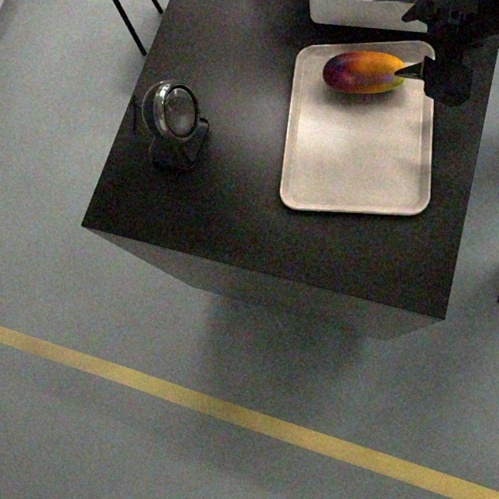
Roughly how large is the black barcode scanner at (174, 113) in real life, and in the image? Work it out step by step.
Actual size ~ 15.0 cm
Edges: (169, 80), (183, 169)
Apparent size = sqrt((183 - 169)**2 + (169 - 80)**2) = 90 px
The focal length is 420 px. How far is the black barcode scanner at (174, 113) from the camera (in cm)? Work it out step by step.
Depth = focal length * actual size / apparent size = 420 * 15.0 / 90 = 70.0 cm
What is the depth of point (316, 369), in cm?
138.4
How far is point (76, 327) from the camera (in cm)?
159.4
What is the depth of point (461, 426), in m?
1.259
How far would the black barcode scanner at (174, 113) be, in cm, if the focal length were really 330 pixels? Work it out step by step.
Depth = focal length * actual size / apparent size = 330 * 15.0 / 90 = 55.0 cm
